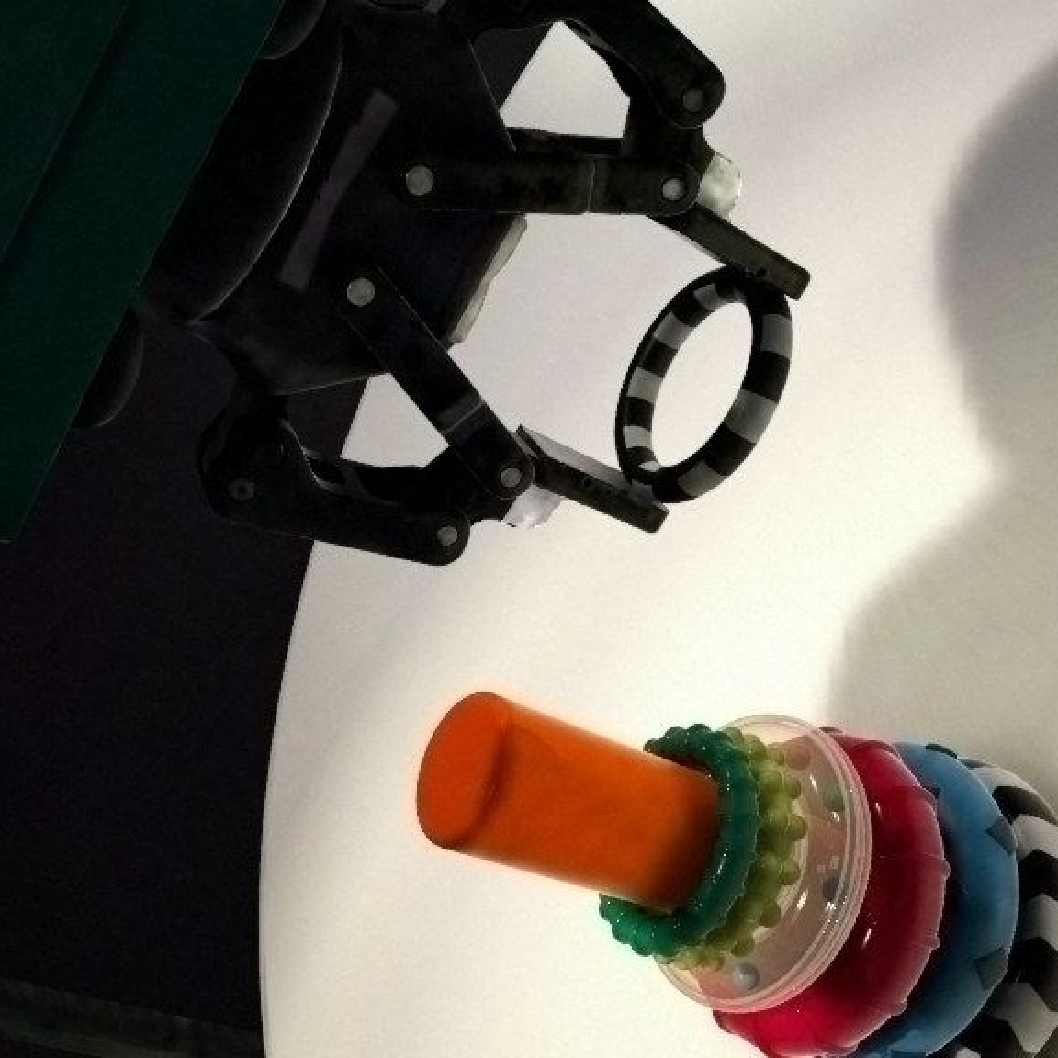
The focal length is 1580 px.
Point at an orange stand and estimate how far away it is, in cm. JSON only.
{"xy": [640, 825], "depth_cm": 40.2}
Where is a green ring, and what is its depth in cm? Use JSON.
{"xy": [702, 911], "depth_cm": 40.5}
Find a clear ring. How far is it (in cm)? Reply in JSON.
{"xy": [832, 900], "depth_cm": 40.9}
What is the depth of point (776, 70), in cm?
76.5
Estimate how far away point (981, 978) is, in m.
0.430
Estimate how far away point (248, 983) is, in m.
1.480
